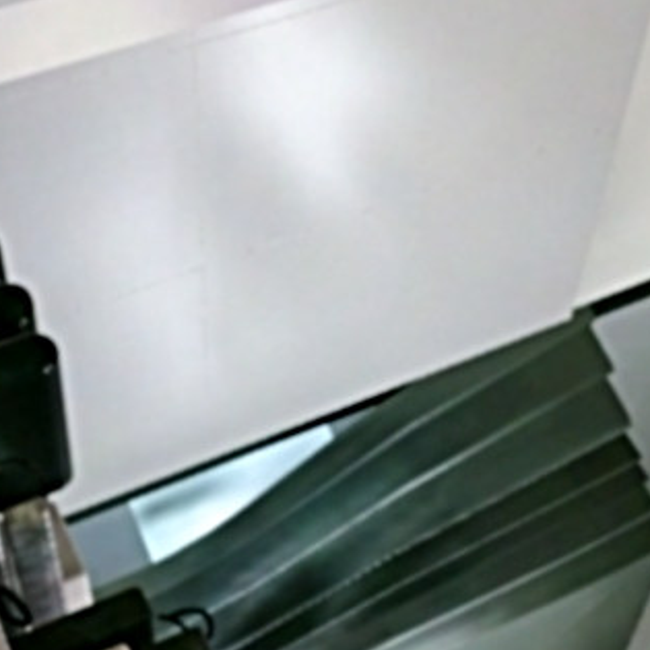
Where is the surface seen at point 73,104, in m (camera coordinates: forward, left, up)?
(1.317, 0.249, 0.218)

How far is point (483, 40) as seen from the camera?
60.76 inches

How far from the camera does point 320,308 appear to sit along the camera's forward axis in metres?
1.748

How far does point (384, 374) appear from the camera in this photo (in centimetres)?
193.2

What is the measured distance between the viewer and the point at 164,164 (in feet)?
4.702

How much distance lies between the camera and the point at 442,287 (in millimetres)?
1849

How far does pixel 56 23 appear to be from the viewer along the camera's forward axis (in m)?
1.242

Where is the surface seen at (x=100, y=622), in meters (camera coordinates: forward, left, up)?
(0.770, 0.130, -0.172)

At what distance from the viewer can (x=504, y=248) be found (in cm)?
185.5

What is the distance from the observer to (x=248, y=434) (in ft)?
6.138

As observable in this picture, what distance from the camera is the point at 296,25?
138.9 centimetres
